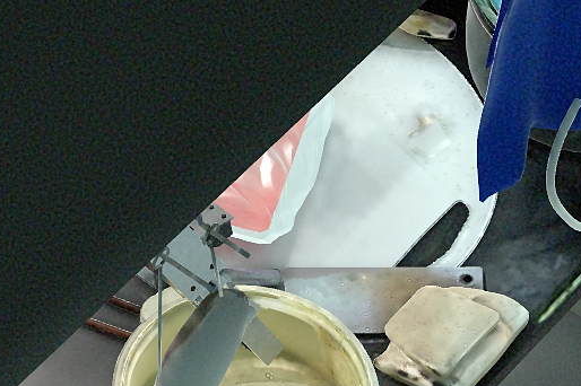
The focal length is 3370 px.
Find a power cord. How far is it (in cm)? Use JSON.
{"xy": [577, 106], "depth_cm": 263.2}
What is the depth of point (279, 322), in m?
2.816
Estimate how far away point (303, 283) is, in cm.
288.4
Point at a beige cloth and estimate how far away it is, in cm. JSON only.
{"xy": [452, 341], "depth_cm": 281.3}
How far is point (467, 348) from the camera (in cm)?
281.4
